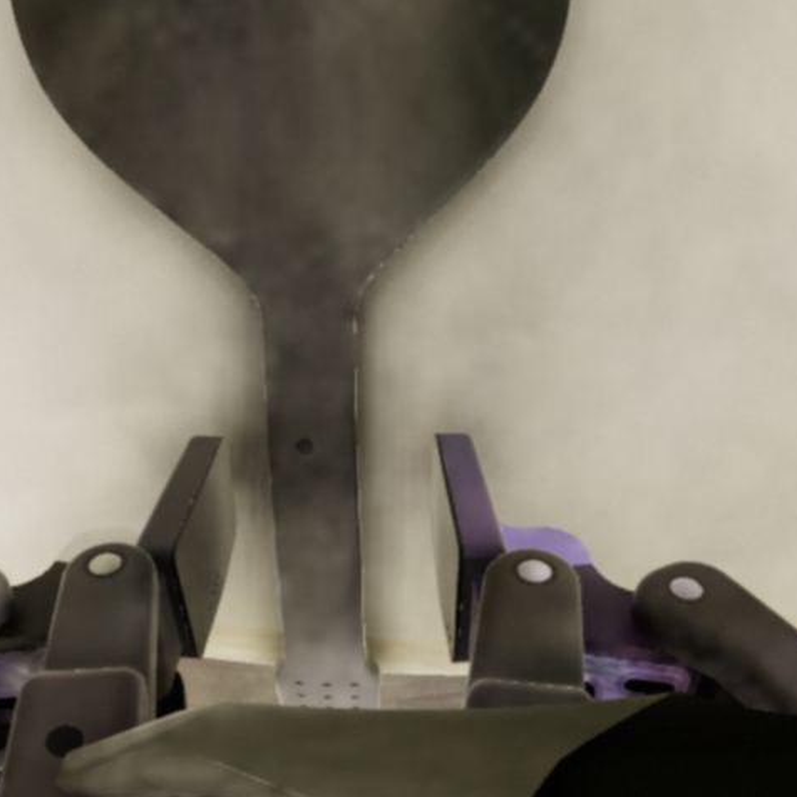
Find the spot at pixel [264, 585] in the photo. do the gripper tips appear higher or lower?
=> higher
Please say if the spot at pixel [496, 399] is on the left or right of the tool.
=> right
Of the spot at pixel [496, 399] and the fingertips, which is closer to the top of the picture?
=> the spot at pixel [496, 399]
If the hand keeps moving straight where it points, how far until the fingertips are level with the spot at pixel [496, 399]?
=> ~6 millimetres
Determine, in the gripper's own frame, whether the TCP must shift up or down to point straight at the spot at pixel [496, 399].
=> up
